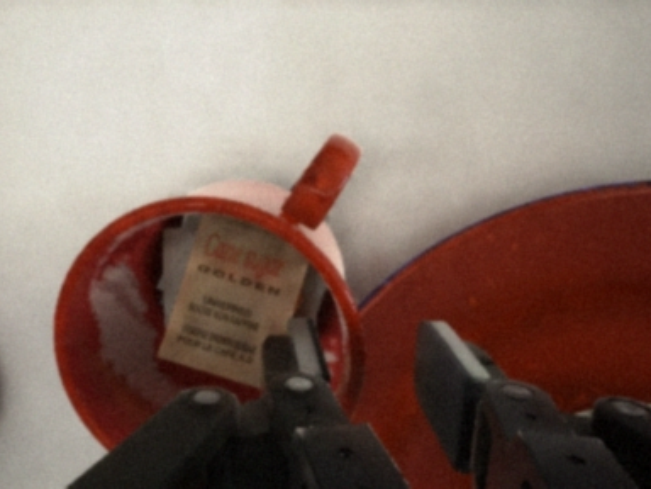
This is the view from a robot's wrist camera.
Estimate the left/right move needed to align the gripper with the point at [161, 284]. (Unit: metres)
0.063 m to the left
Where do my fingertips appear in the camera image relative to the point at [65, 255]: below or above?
below
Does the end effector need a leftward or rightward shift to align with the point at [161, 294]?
left
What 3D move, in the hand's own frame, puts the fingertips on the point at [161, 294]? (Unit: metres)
0.064 m to the left, 0.013 m down, 0.090 m forward
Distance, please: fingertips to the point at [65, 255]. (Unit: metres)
about 0.146 m
